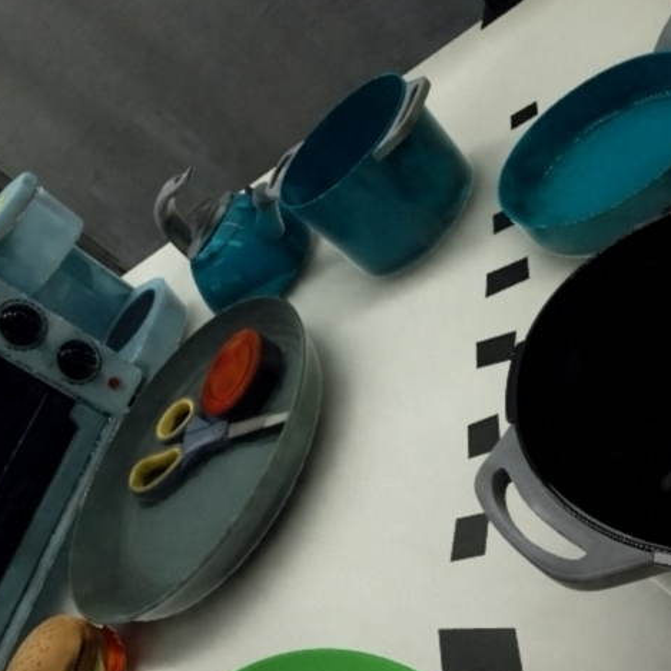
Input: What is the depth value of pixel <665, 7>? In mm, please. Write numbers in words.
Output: Four hundred seventeen millimetres.
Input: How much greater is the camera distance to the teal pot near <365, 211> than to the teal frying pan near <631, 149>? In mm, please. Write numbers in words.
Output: Sixty-three millimetres.
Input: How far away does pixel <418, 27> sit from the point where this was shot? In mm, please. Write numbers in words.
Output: Nine hundred twenty-eight millimetres.
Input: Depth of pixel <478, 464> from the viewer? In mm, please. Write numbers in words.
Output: Three hundred sixteen millimetres.
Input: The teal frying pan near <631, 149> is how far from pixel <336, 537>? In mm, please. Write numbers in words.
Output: Two hundred fifty-six millimetres.
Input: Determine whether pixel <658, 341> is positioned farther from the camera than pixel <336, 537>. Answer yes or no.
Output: No.
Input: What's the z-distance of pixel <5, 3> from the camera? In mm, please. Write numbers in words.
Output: One thousand forty-two millimetres.
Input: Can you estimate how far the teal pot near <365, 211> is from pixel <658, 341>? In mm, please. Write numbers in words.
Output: Two hundred twenty-three millimetres.
